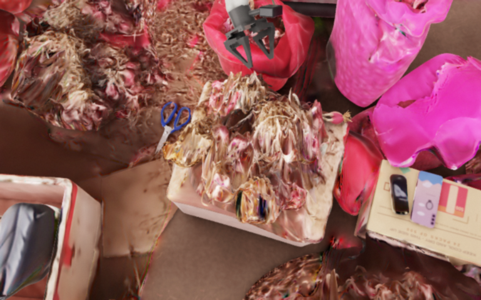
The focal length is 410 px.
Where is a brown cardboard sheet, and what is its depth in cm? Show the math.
Pixel: (127, 216)
Opposite edges: (135, 167), (142, 254)
Apparent size = √((142 − 135)² + (254 − 167)²) = 87 px
Actual size ≈ 30.2 cm
Distance from the camera = focal length × actual size ÷ apparent size = 410 × 30.2 ÷ 87 = 142.3 cm
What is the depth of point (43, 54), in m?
1.413
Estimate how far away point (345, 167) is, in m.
1.267
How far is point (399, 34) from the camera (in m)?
1.125
